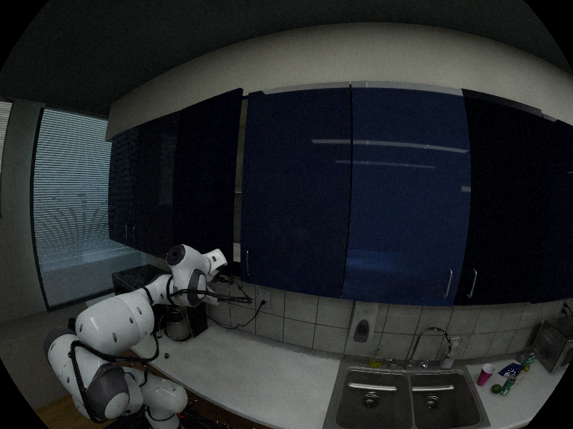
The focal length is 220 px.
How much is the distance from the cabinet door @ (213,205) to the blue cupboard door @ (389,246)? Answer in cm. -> Approximately 70.2 centimeters.
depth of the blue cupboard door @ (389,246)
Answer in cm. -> Approximately 70.5 centimeters.
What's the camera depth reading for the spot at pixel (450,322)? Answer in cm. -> Approximately 91.5 centimeters.
